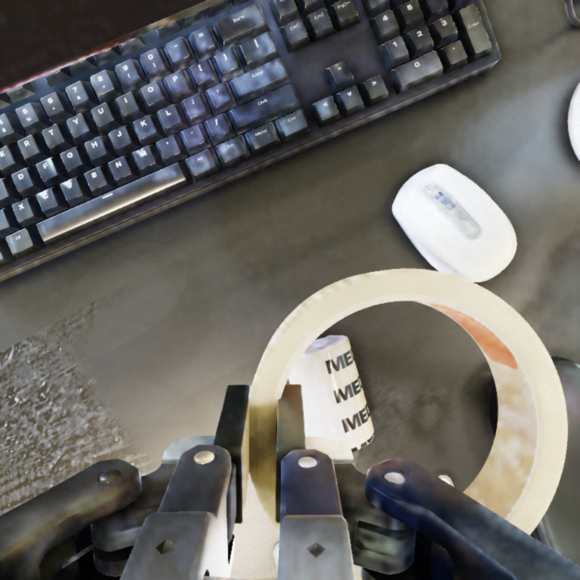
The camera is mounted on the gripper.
[INFO] measured depth of the white computer mouse at <439, 200>: 366 mm
[INFO] depth to the tape roll at <533, 381>: 146 mm
[INFO] the spot at pixel <71, 226> z distance from camera: 363 mm
[INFO] point-to-point distance the white computer mouse at <439, 200>–the tape roll at <533, 381>: 241 mm
[INFO] the spot at pixel <442, 168> distance to camera: 378 mm
[INFO] the spot at pixel <256, 11> camera range: 349 mm
[INFO] foreground pick, the spot at pixel <518, 563> vs the spot at pixel <347, 281>: the spot at pixel <518, 563>
